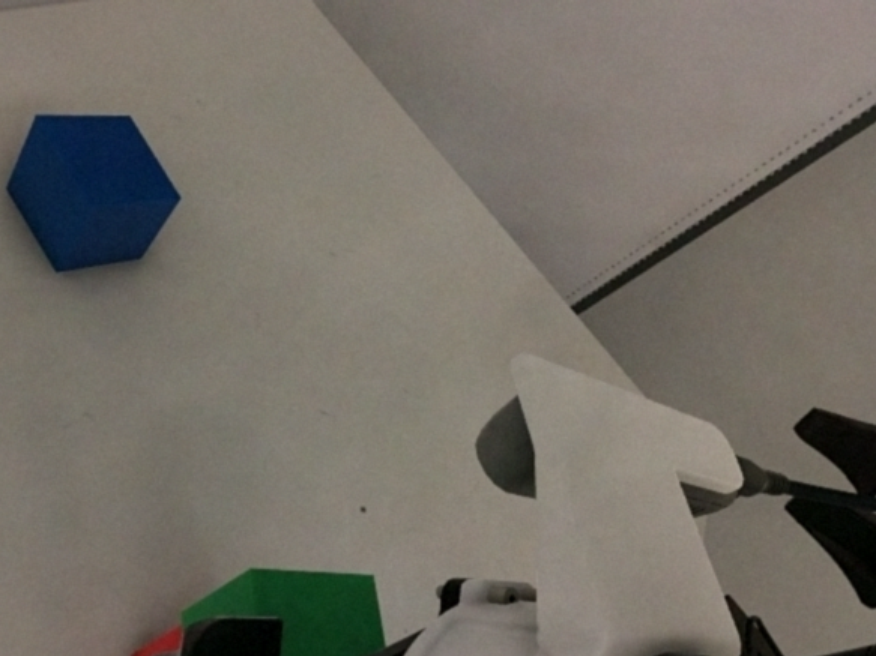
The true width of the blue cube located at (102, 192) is 7.0 cm.
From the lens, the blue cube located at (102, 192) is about 32.8 cm away.
